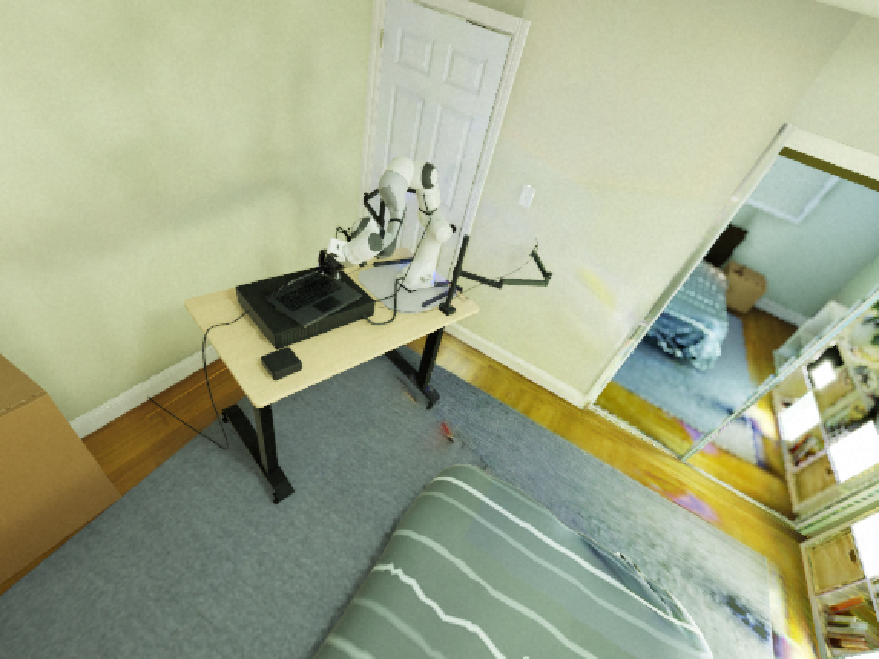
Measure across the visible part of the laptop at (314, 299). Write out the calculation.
Real span ≈ 18.8 cm
Edges: (302, 276), (323, 316)
Span in the image = √((323 - 302)² + (316 - 276)²) = 45 px
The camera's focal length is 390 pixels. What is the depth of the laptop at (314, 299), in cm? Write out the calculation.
Depth = focal length × real span / span in the image = 390 × 18.8 / 45 = 162.9 cm
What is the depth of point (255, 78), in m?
1.900
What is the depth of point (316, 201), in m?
2.674
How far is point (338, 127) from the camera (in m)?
2.515
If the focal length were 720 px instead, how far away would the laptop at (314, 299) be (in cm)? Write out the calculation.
Depth = focal length × real span / span in the image = 720 × 18.8 / 45 = 300.8 cm
